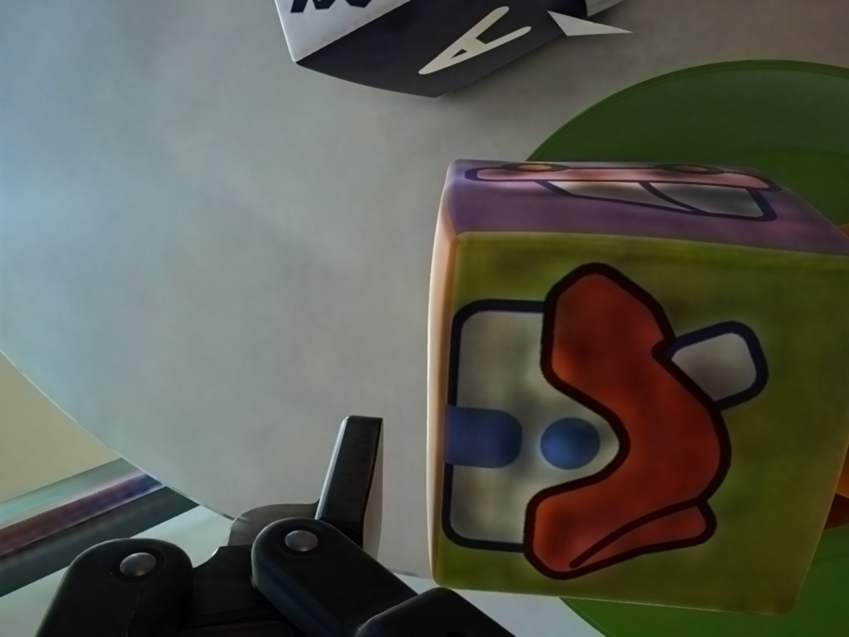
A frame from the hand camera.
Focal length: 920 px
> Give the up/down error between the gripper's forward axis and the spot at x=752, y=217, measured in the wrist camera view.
4 cm up.
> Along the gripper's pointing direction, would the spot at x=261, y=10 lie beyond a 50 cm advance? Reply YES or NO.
NO.
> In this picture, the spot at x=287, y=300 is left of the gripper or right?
Left.
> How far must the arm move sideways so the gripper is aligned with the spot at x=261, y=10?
11 cm left.
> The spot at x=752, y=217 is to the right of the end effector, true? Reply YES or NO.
YES.
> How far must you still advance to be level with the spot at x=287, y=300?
22 cm.
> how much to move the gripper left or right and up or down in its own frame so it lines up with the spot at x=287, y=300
10 cm left; 4 cm down.
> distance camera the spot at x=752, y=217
17 cm.
